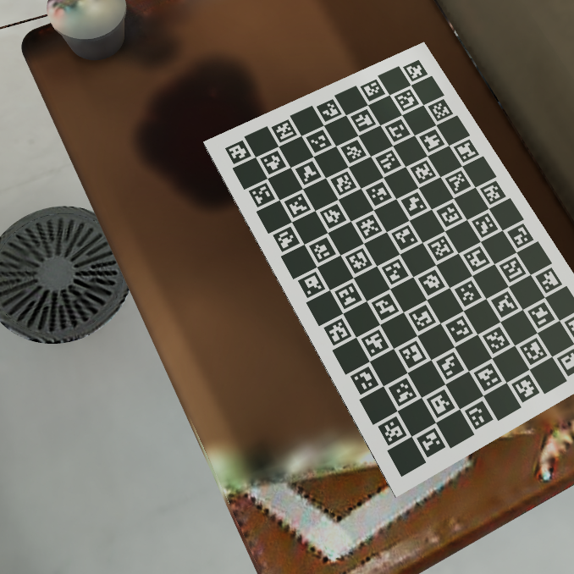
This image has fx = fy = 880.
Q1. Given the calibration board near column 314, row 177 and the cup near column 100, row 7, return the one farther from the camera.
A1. cup

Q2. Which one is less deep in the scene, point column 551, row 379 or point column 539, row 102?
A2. point column 551, row 379

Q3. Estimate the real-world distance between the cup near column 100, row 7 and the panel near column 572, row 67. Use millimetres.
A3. 425

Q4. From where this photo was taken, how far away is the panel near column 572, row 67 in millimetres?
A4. 716

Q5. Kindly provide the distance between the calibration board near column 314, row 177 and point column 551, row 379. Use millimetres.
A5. 232

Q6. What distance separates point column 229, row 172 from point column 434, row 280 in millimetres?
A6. 176

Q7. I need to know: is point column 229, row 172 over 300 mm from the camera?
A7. yes

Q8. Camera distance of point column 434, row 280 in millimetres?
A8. 650

